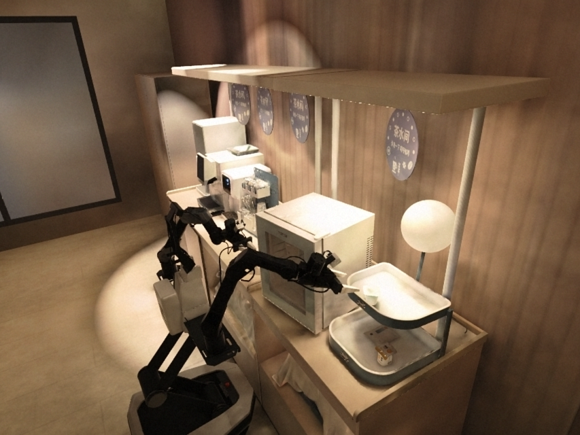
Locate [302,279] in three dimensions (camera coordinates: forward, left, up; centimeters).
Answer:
(130.1, -4.2, -22.0)

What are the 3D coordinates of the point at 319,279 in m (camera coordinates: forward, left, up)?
(1.305, -0.103, -0.221)

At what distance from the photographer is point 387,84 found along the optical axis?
1.121 metres

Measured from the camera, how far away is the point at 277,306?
5.695 feet

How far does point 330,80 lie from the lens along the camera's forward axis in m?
1.323

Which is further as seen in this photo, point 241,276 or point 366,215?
point 366,215

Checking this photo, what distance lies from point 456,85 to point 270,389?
1.735m

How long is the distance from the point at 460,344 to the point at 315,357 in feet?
1.944

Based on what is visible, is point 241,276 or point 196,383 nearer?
point 241,276

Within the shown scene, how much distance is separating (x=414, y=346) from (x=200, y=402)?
1.174 metres

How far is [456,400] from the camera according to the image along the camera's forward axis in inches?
62.92

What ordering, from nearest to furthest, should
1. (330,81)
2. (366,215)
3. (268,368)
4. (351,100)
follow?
1. (351,100)
2. (330,81)
3. (366,215)
4. (268,368)

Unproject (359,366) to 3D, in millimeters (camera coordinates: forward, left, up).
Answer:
(1351, -253, -545)

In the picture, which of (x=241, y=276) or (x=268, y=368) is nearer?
(x=241, y=276)

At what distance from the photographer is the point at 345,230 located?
1.481 metres

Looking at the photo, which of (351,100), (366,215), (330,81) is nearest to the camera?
(351,100)

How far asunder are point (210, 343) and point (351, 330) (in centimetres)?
59.8

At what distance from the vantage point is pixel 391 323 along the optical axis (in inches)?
51.01

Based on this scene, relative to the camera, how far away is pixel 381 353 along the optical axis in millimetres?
1391

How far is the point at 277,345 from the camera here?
2.114 metres

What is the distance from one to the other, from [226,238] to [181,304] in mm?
382

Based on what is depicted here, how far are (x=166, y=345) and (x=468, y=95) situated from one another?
1745 mm

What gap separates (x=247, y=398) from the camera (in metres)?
2.048
